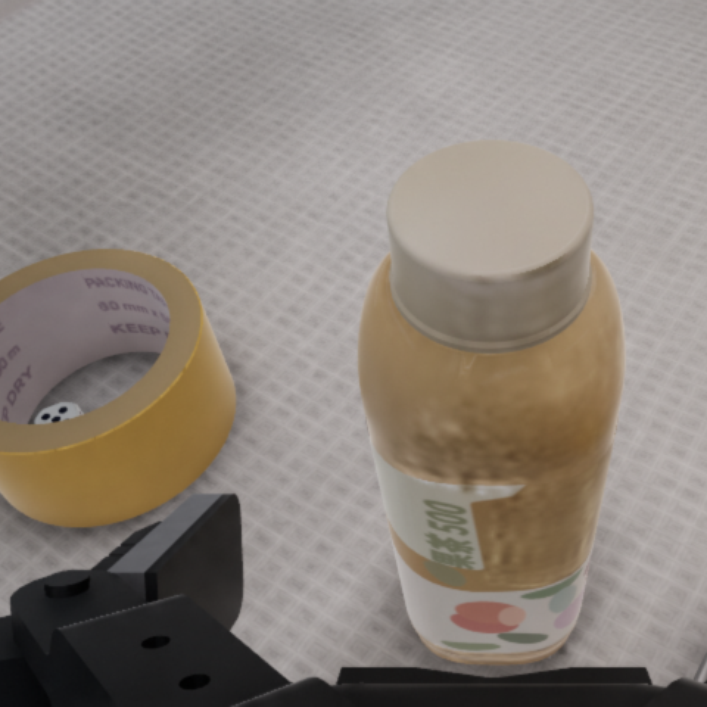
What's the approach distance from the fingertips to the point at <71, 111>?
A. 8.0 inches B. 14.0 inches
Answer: B
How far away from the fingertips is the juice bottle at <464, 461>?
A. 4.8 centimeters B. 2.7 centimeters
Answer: B
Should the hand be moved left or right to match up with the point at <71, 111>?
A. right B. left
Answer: B
